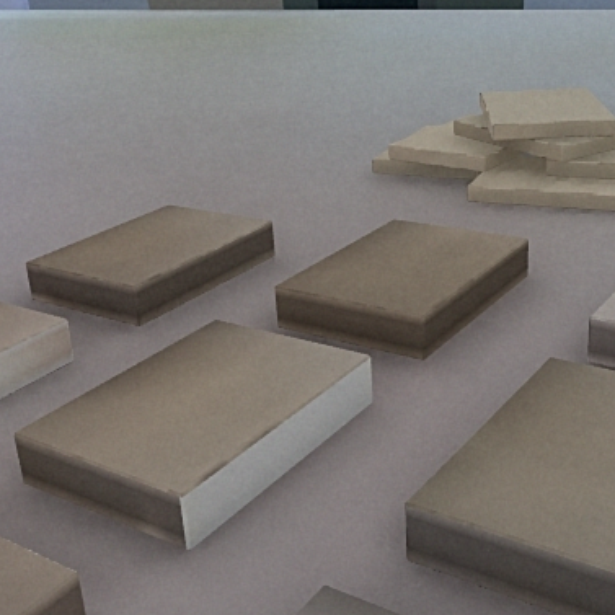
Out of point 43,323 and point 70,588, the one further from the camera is point 43,323.
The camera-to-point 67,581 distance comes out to 4.9 in.
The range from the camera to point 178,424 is 6.3 in.
